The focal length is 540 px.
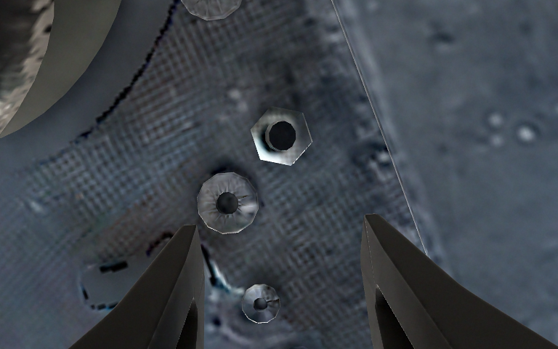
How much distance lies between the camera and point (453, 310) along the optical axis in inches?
2.81

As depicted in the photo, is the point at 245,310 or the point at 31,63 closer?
the point at 31,63

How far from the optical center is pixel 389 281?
90 mm

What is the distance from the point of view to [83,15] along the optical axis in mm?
146

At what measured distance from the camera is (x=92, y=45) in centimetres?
16.0

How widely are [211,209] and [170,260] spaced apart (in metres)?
0.074

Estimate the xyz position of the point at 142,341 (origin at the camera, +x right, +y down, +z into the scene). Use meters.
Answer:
(-0.017, 0.021, 0.068)

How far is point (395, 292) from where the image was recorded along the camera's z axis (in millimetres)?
87

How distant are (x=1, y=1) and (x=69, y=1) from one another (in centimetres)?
7.1

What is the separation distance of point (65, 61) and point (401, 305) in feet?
0.381

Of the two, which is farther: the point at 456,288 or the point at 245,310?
the point at 245,310

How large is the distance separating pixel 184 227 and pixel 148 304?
3.0 centimetres

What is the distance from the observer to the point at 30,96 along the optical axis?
0.152 meters

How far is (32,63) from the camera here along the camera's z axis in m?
0.086

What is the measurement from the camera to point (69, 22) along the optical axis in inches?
5.57

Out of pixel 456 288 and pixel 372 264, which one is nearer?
pixel 456 288

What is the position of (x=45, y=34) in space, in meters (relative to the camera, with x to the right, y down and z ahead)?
(-0.036, -0.021, 0.083)
